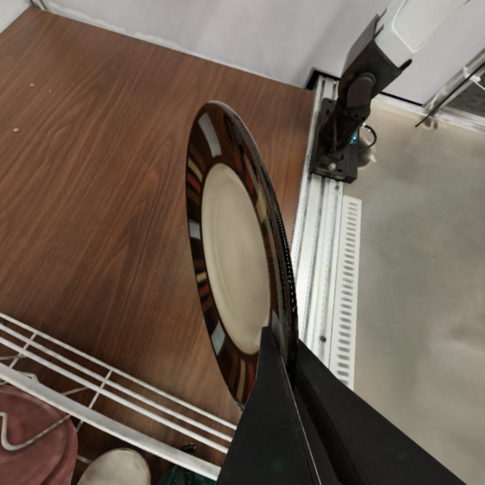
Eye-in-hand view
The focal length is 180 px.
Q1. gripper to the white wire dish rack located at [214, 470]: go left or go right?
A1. The white wire dish rack located at [214, 470]? left.

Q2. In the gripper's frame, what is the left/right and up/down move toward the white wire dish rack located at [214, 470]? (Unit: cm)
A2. Shift 3.9 cm left and 14.7 cm down.

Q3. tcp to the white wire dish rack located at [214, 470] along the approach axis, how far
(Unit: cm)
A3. About 0.5 cm.

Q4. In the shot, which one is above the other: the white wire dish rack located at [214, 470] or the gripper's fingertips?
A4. In the shot, the gripper's fingertips are above the white wire dish rack located at [214, 470].

